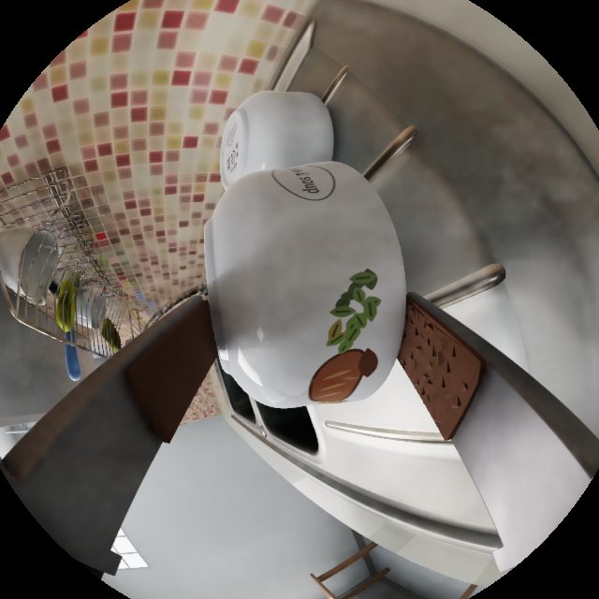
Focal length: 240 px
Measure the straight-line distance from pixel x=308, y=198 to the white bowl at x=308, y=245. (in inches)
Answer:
0.8 in
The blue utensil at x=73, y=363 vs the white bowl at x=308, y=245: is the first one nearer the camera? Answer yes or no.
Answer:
no
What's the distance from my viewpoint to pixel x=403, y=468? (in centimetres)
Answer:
15.1 cm
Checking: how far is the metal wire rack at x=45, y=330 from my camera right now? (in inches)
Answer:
6.5 in
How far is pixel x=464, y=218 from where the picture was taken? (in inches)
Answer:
3.7 in
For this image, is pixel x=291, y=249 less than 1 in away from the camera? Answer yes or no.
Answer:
no
